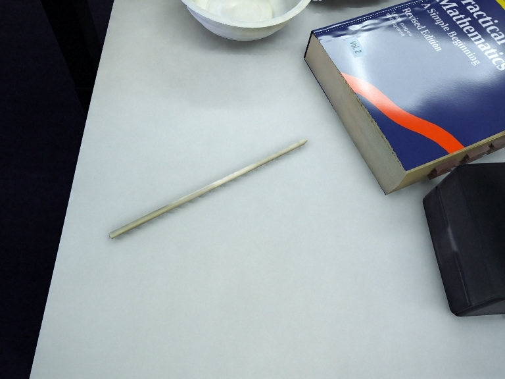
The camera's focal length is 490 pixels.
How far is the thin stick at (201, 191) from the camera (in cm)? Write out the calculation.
Actual size ~ 21.0 cm
Edges: (110, 236), (307, 139)
Size in pixels = sqrt((307 - 110)**2 + (236 - 139)**2) = 220 px
Distance = focal length * actual size / size in pixels = 490 * 21.0 / 220 = 46.8 cm
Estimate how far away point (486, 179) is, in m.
0.407
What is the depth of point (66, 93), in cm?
139.5
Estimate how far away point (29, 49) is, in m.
1.454
